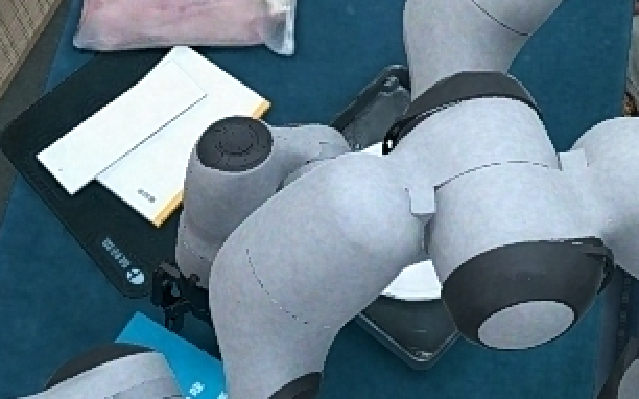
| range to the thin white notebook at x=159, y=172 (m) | 1.64 |
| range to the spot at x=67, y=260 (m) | 1.60 |
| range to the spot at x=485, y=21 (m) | 1.19 |
